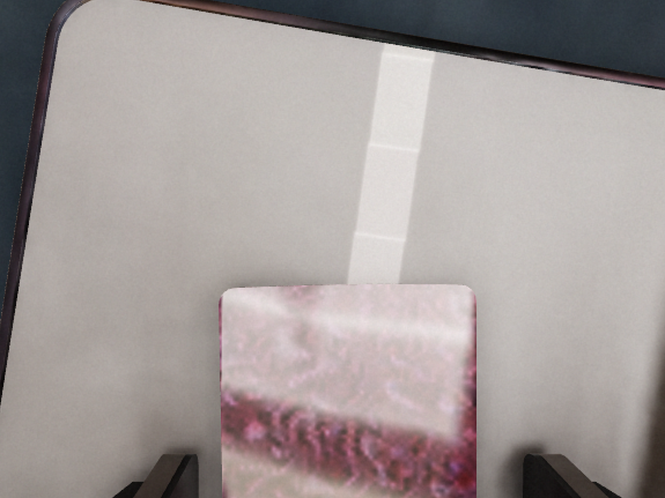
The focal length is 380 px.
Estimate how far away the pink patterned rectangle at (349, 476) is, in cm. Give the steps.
True size: about 5.7 cm
Edge pixels: (222, 476), (476, 476)
Apparent size = 476 - 222 = 254 px
Depth = focal length * true size / apparent size = 380 * 5.7 / 254 = 8.5 cm
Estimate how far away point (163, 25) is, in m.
0.09
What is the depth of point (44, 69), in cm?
8.5
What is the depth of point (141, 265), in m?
0.09
